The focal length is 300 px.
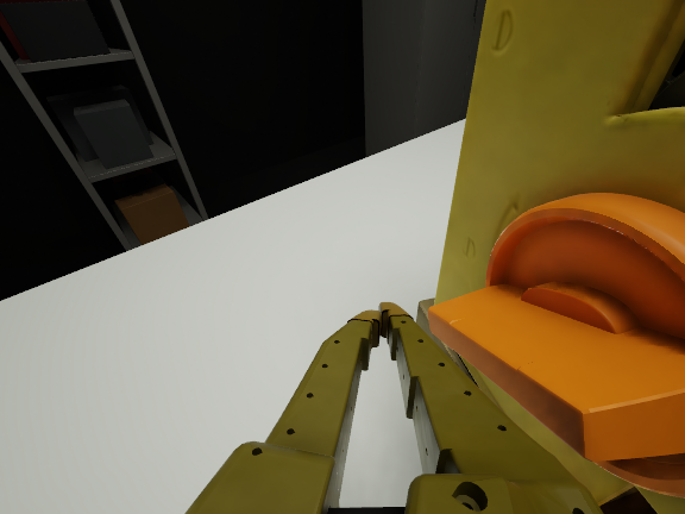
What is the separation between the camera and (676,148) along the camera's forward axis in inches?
2.87

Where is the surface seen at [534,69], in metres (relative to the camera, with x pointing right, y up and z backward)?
(0.068, 0.066, -0.107)

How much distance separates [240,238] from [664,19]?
1.539ft

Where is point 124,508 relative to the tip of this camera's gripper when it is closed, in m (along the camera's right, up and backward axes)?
(-0.157, -0.160, -0.102)

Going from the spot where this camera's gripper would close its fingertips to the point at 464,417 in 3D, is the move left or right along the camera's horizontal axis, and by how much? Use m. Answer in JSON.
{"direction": "right", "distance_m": 0.026}

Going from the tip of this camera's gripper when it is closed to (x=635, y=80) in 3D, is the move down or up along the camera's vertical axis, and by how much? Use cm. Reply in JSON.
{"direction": "up", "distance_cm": 6.7}

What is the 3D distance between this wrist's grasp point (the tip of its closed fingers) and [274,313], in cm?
25.2

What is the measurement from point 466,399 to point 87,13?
1.732 meters

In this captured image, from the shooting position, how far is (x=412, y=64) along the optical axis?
163.8 centimetres

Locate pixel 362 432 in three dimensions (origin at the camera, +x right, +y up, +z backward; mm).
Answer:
(15, -142, -244)

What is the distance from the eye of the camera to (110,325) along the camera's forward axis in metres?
0.353

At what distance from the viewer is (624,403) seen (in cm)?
6.1

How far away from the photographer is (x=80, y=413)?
27.4cm

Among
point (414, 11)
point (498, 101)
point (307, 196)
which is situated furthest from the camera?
point (414, 11)

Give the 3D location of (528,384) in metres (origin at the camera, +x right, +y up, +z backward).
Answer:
(0.047, -0.032, -0.076)

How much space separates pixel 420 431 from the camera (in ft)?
0.245

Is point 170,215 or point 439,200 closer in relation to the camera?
point 439,200

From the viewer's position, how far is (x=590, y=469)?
11.8 centimetres

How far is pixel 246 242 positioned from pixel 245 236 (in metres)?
0.018

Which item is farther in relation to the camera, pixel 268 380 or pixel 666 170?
pixel 268 380

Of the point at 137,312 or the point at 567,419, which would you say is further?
the point at 137,312

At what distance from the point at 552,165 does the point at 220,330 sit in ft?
1.087

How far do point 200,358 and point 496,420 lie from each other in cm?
31.1

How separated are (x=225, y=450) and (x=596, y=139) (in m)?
0.296

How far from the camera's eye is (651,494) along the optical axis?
96 millimetres

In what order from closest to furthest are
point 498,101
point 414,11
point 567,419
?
point 567,419 < point 498,101 < point 414,11

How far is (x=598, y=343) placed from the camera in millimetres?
81
